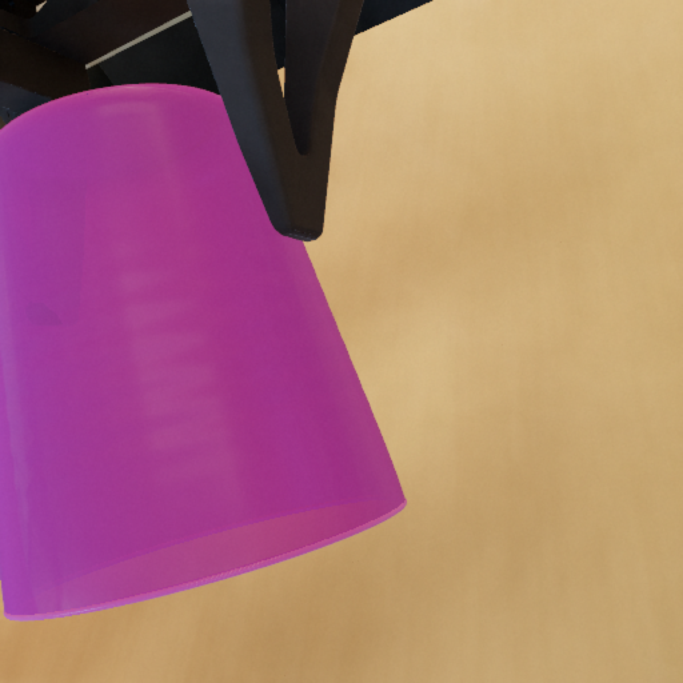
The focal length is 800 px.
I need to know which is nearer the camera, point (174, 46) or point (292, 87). Point (292, 87)
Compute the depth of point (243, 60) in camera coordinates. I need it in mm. 137 millimetres
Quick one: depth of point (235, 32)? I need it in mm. 135 millimetres
